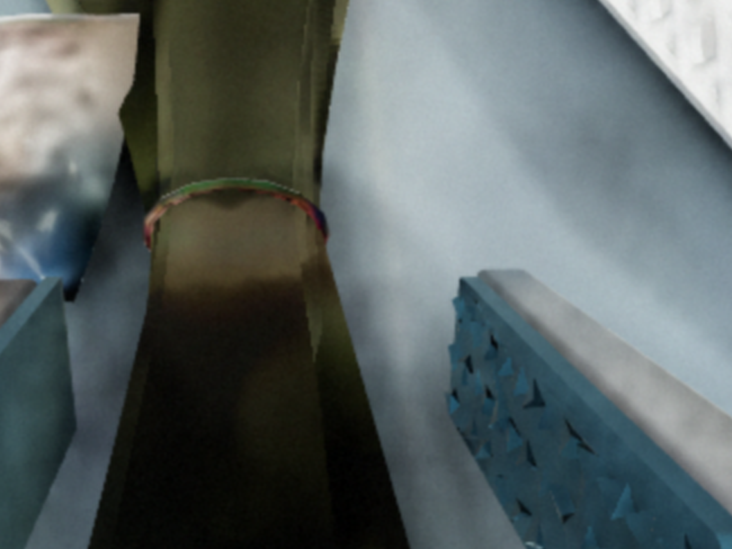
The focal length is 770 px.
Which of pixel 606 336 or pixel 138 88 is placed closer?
pixel 606 336

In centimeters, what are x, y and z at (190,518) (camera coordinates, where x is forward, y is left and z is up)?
(7.4, 1.7, -2.4)

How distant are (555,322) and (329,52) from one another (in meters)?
0.073

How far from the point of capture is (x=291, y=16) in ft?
0.386

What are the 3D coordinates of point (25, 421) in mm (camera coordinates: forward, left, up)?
(70, 33, -14)

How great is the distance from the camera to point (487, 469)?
0.082 metres

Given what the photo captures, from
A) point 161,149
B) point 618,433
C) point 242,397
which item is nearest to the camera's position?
point 618,433

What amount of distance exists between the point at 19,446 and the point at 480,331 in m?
0.048

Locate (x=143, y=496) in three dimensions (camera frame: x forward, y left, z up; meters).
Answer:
(0.076, 0.023, -0.023)

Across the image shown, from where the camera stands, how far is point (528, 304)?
81mm

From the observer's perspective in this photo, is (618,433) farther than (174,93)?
No

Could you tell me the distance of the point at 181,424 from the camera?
8.0 centimetres

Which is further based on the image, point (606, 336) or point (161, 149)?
point (161, 149)

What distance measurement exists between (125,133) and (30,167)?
0.015 m

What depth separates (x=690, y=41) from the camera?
139 mm

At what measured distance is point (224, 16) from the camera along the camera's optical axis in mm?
115

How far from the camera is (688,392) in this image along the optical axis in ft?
0.203

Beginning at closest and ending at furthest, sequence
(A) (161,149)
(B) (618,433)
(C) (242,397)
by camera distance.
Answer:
(B) (618,433)
(C) (242,397)
(A) (161,149)

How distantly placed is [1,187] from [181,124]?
0.027 metres

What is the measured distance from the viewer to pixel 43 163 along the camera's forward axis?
0.105m

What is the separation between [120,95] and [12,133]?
0.019 m

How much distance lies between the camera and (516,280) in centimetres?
9.0
